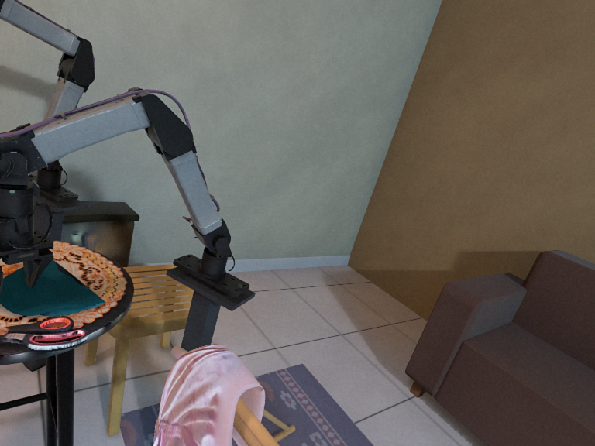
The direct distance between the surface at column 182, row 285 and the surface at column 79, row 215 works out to 60 centimetres.
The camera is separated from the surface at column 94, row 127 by 61 centimetres.
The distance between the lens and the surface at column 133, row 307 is 114 centimetres.
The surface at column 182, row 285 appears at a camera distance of 135 centimetres.
